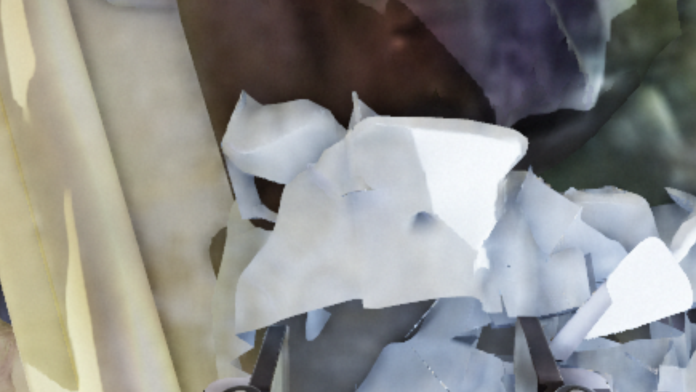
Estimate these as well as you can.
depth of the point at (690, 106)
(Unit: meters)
0.225 m or so.
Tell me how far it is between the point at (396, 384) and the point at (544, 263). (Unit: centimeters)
Straight line: 8.3 cm.
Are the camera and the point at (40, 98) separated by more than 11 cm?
Yes.
